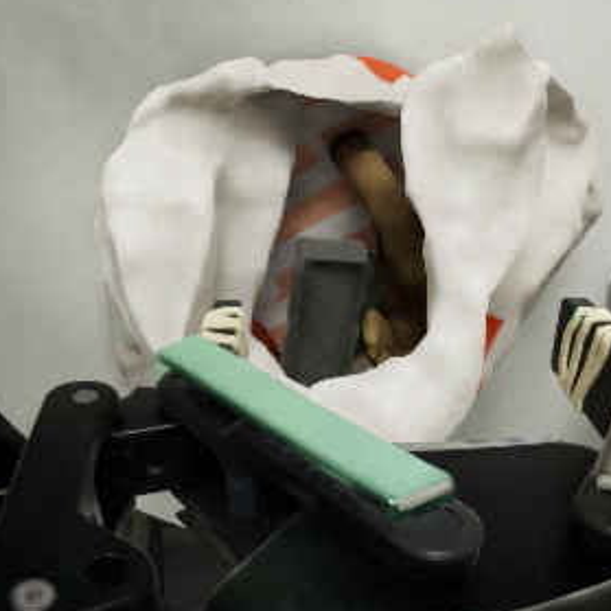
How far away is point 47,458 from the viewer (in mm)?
88

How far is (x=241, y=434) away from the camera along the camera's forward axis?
9.1cm

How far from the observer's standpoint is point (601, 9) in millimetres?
405

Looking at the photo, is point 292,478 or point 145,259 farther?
point 145,259

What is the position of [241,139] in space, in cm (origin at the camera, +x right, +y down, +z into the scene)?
(-4.0, -10.5, 38.0)

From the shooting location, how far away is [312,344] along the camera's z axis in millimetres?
438

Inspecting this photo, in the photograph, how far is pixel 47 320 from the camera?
0.468 metres

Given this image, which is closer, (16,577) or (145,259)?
(16,577)

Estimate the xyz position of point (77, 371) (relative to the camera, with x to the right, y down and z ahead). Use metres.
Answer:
(-0.193, 0.057, 0.500)

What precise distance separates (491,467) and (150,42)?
1.196ft

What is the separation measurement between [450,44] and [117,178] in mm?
252

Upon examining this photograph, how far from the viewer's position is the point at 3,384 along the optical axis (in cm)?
49.4

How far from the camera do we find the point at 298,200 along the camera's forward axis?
0.449 meters

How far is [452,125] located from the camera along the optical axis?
30.5 centimetres

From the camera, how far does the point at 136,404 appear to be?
0.375ft

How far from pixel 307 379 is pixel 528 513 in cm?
37.2

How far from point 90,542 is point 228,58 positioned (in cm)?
36.9

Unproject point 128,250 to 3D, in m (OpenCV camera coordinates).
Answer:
(-0.092, -0.028, 0.312)

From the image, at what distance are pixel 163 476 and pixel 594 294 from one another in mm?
541

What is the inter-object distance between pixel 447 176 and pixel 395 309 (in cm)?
16.1
